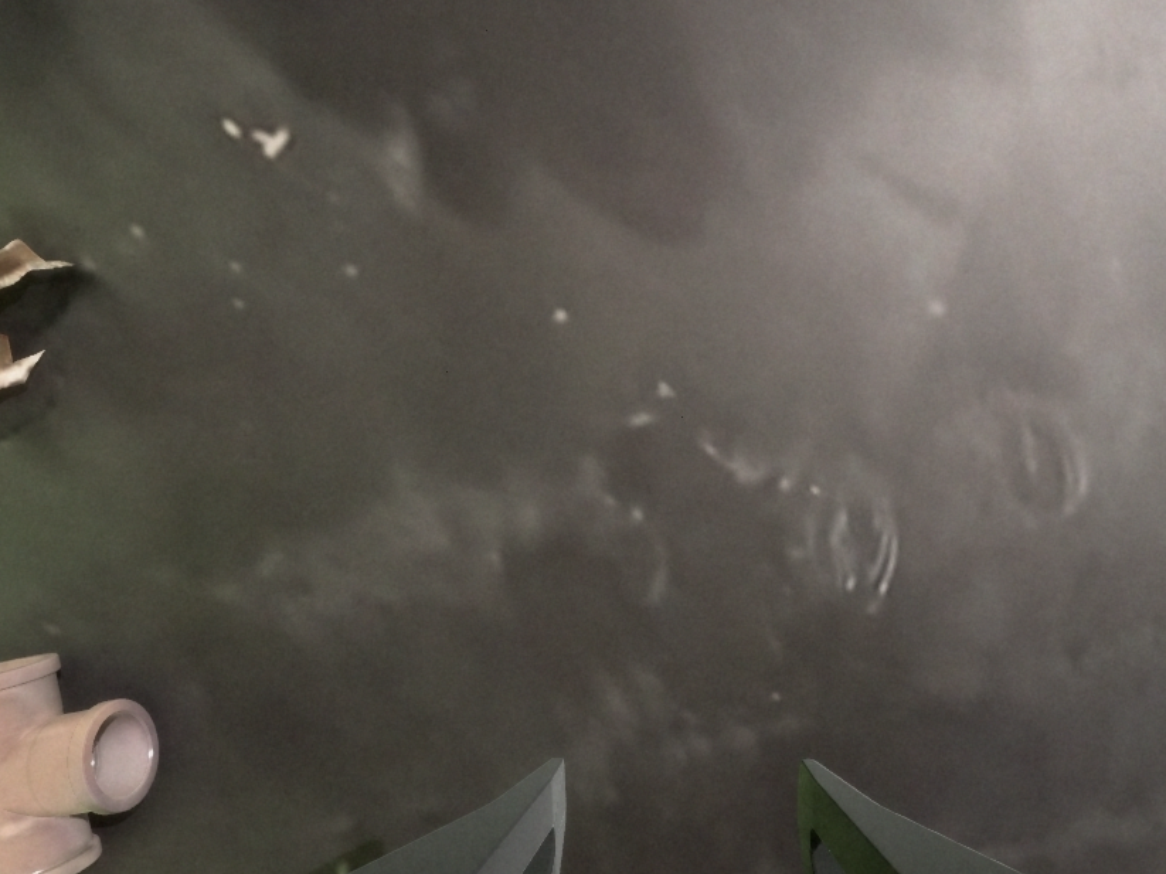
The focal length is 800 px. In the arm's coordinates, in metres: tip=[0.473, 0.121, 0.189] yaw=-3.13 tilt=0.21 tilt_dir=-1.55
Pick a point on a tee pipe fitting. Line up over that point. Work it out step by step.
Tee pipe fitting: pixel (10, 782)
Spot straight below the gripper: (679, 653)
Gap right in the image ≈ -0.201 m
Gap up in the image ≈ -0.031 m
Image right, in the arm's axes = (cos(yaw), sin(yaw)) = (cos(-3.13), sin(-3.13)) = (-1.000, -0.012)
Image up, in the arm's axes = (-sin(yaw), cos(yaw)) = (0.012, -1.000)
Move = gap right × image right + gap up × image up = -0.201 × (-1.000, -0.012) + (-0.031) × (0.012, -1.000) = (0.201, 0.033) m
Goal = tip + move = (0.473, 0.121) + (0.201, 0.033) = (0.674, 0.154) m
Length of the move = √(0.201² + 0.033²) = 0.204 m
Lined up before the move (within 0.02 m)? 0.204 ≥ 0.02, so no
